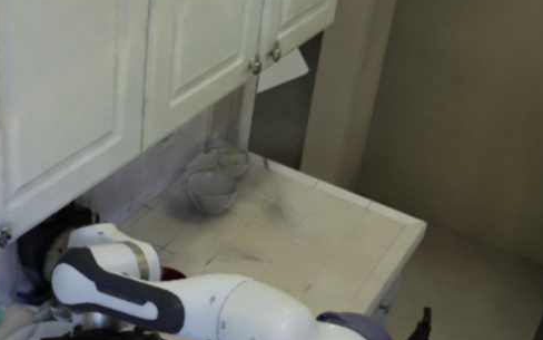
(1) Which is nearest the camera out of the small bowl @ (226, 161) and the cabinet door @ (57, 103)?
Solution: The cabinet door
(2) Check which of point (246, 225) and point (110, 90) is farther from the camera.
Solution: Point (246, 225)
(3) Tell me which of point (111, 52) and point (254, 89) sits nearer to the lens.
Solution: Point (111, 52)
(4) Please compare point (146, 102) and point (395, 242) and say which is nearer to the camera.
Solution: Point (146, 102)
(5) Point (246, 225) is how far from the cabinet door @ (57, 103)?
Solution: Roughly 0.99 m
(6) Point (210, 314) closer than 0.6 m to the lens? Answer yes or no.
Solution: No
